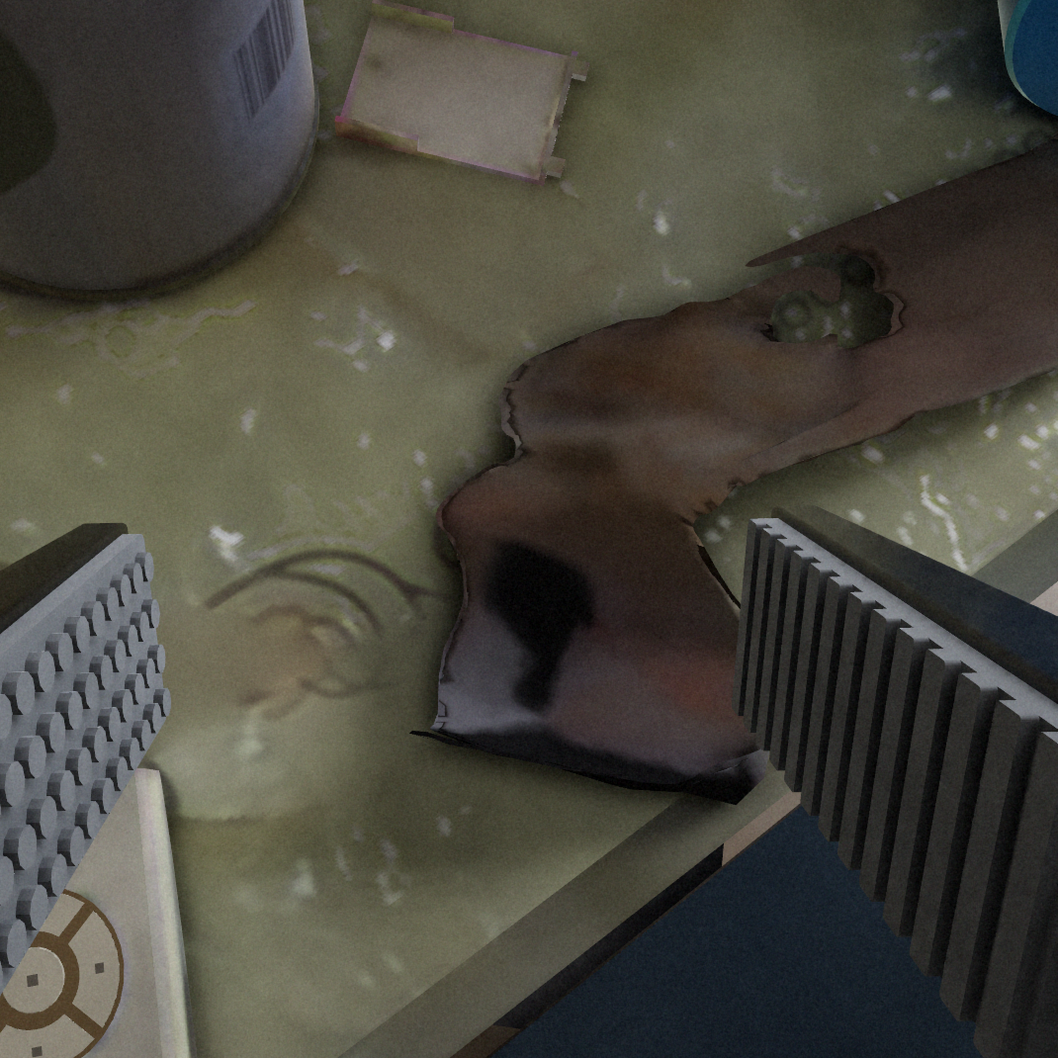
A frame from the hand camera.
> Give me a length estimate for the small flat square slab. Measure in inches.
2.1in
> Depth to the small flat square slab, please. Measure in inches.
9.0in
